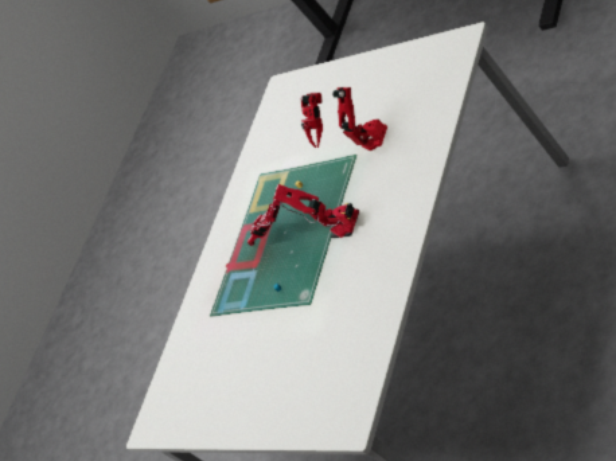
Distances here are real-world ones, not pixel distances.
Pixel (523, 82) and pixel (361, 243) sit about 4.9 ft from each other.
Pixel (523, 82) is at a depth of 15.8 ft.
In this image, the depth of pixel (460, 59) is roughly 12.9 ft.
